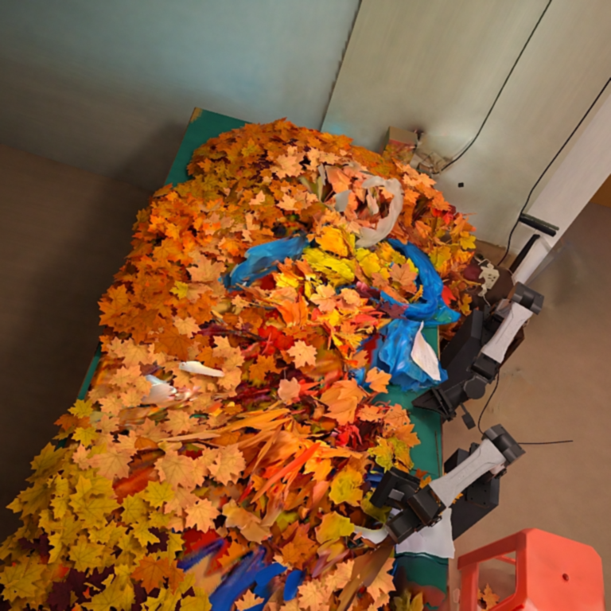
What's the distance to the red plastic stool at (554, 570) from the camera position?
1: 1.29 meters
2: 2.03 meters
2
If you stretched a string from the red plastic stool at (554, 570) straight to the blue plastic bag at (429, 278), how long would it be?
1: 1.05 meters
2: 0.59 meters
1
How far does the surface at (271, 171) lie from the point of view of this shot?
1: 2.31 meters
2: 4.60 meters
1
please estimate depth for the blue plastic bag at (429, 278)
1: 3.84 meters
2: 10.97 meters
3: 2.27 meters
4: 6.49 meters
3
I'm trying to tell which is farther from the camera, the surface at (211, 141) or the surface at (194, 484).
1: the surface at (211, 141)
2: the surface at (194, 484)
1
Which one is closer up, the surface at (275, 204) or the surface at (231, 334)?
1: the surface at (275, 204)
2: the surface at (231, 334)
2
